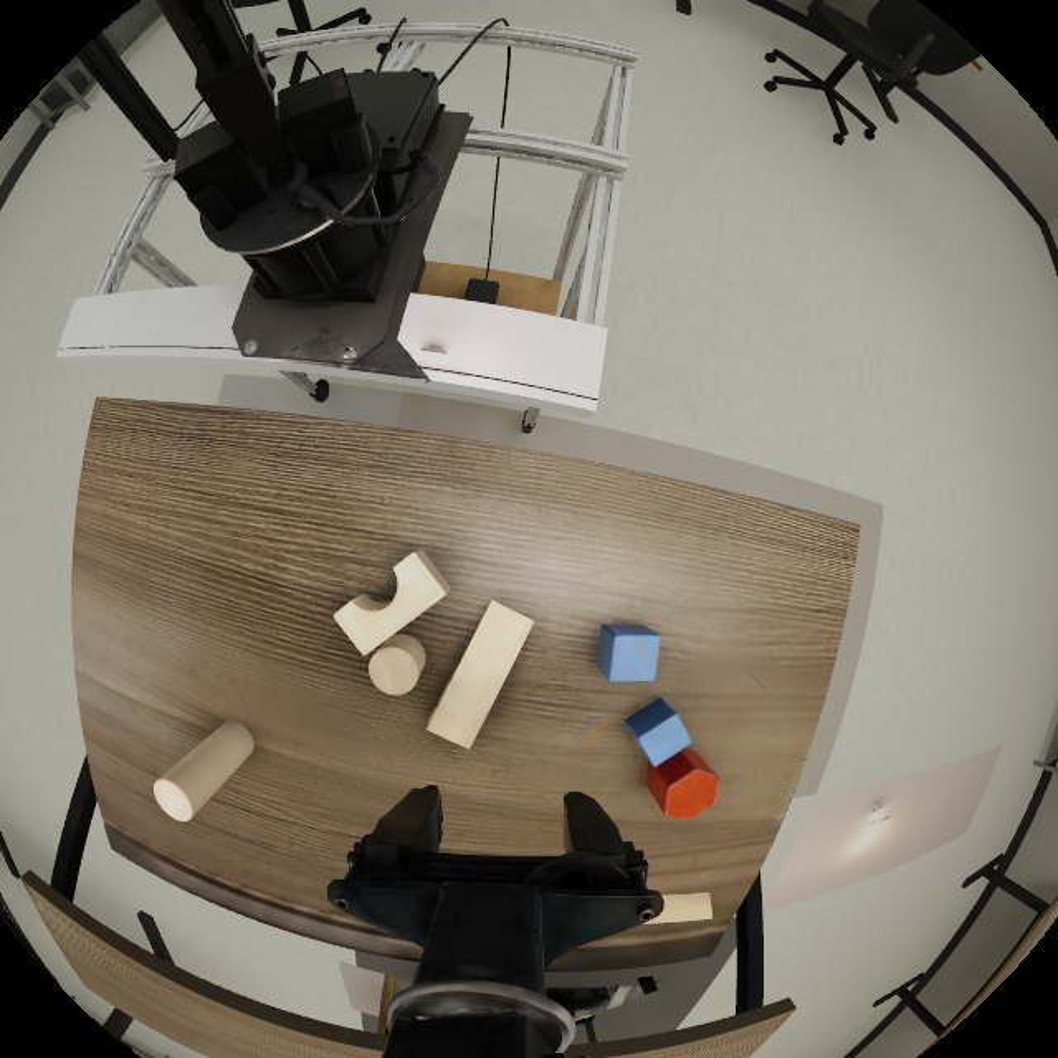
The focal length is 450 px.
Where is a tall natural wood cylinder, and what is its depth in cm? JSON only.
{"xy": [214, 762], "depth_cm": 20.5}
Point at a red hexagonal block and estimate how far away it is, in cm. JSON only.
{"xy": [676, 791], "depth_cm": 24.1}
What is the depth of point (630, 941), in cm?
28.3
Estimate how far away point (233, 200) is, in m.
0.150
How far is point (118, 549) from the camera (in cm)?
24.5
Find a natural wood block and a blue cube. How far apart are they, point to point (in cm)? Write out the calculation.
Natural wood block: at (495, 652), depth ≈ 26.3 cm
Blue cube: at (652, 731), depth ≈ 25.1 cm
Difference across the image ≈ 10.8 cm
Depth difference = 26.3 - 25.1 = 1.2 cm
Straight-line distance = √(difference across the image² + depth difference²) = √(10.8² + 1.2²) = 10.9 cm
